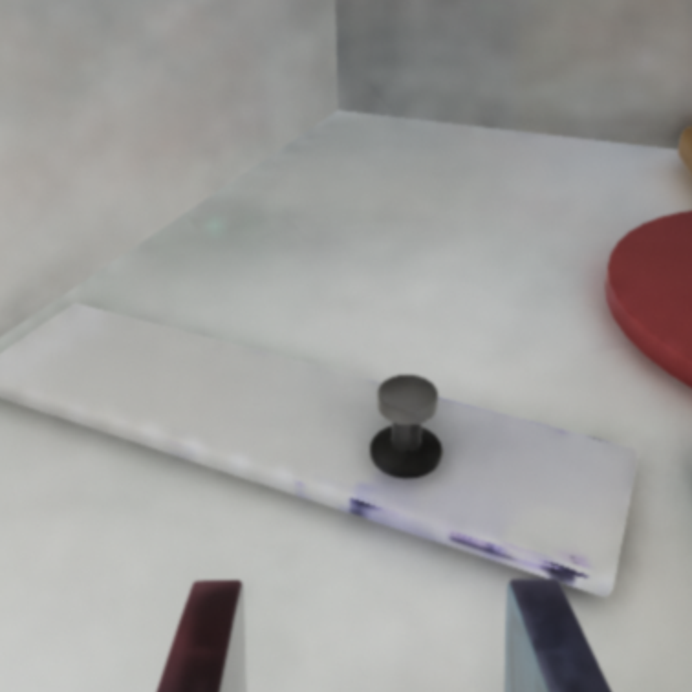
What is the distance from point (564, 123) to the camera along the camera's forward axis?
0.456 meters

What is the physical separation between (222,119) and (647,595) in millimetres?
298

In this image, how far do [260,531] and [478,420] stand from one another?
0.231 ft

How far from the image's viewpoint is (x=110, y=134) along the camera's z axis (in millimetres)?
311

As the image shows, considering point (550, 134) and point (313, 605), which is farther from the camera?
point (550, 134)

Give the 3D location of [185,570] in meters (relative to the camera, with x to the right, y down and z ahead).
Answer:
(-0.040, 0.055, 0.193)

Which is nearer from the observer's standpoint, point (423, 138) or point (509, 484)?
point (509, 484)

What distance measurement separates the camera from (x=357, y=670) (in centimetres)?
17.0

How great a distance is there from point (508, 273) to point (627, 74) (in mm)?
192

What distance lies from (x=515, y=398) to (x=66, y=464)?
0.139 m

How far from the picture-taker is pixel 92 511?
0.210 meters

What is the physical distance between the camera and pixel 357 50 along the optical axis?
484 mm

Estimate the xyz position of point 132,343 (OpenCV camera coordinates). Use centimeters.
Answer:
(-7.3, -0.1, 26.2)

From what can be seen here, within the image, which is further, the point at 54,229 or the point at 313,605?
the point at 54,229

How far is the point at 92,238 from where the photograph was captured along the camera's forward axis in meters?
0.316

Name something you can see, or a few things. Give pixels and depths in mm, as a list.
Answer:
- long flat slab [240, 405]: 233 mm
- dark grey knob [396, 456]: 206 mm

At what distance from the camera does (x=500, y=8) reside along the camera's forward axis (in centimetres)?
43.6

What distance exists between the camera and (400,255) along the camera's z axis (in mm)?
332
